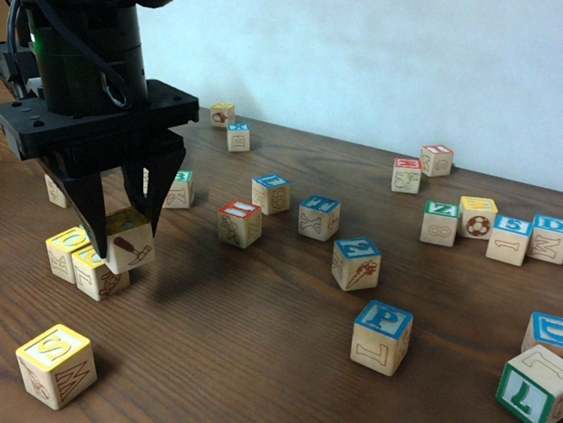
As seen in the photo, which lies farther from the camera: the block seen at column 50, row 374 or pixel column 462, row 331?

pixel column 462, row 331

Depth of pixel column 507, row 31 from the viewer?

554 mm

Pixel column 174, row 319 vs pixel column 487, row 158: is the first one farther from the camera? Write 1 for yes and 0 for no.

0

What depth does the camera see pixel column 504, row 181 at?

602 mm

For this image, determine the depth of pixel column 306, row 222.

463 mm

